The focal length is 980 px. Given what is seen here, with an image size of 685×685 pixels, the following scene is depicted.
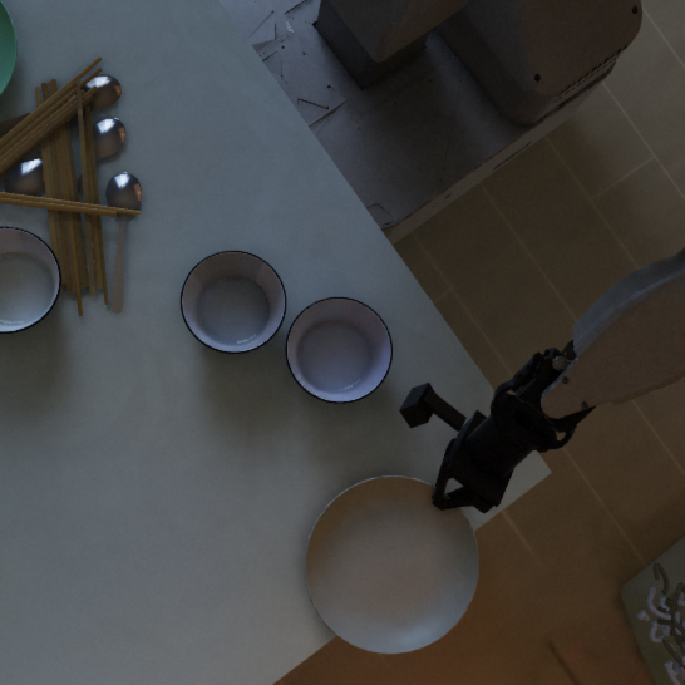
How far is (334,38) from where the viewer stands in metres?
1.394

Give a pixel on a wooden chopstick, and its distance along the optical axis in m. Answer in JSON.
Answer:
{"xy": [137, 212], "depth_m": 1.099}

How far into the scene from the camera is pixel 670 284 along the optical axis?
84.9 cm

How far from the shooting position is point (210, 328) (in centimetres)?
110.1

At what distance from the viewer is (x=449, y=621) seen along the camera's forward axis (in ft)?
3.486

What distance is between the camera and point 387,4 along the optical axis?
1139 millimetres

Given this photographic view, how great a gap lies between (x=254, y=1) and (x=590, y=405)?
0.846 meters

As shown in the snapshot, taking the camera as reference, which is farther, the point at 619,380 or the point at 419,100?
the point at 419,100

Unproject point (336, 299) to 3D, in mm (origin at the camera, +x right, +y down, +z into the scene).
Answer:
(-6, -47, 1066)

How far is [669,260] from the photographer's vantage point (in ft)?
2.904

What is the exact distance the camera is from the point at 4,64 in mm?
1110

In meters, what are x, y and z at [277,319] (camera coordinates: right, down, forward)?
(-0.070, -0.025, 1.070)

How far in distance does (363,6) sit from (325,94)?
9.05 inches

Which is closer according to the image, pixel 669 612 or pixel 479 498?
pixel 479 498

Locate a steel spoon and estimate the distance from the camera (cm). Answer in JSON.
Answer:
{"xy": [109, 132], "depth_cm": 111.6}

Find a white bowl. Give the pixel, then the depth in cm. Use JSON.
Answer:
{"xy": [323, 335], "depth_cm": 111.5}

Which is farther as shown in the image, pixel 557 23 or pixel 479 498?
pixel 557 23

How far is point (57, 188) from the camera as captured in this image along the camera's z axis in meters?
1.103

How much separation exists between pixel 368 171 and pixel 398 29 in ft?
0.825

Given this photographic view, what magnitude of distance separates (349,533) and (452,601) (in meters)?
0.137
